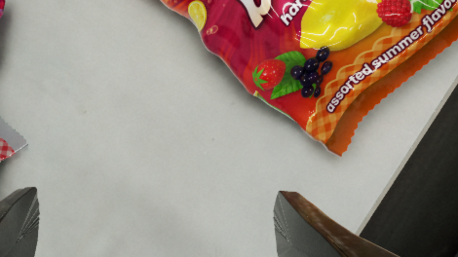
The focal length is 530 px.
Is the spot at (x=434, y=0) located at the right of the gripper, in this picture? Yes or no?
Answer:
Yes
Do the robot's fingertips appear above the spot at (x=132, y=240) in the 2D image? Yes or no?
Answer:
Yes
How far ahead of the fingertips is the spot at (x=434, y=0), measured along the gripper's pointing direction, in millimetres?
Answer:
About 99 mm
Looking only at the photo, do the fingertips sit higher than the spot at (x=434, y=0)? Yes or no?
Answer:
No
